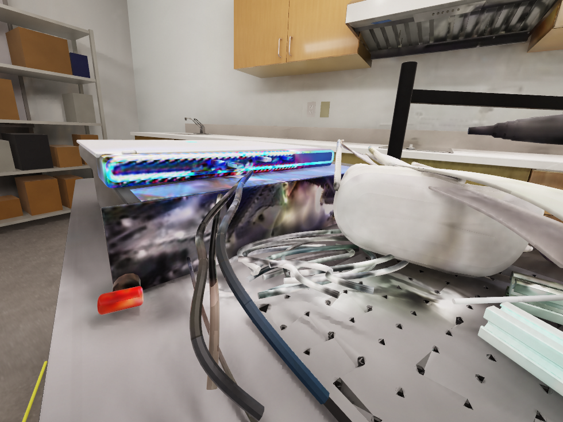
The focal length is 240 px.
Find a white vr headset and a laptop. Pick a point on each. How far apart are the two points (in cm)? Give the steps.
White vr headset: pixel (401, 225), depth ≈ 24.7 cm
Laptop: pixel (105, 161), depth ≈ 24.4 cm
Offset across the image ≈ 30.4 cm
Depth offset = 24.7 - 24.4 = 0.3 cm
Straight-line distance = √(offset across the image² + depth offset²) = √(30.4² + 0.3²) = 30.4 cm
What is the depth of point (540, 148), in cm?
126.3
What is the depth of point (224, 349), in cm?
17.8
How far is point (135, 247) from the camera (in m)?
0.221
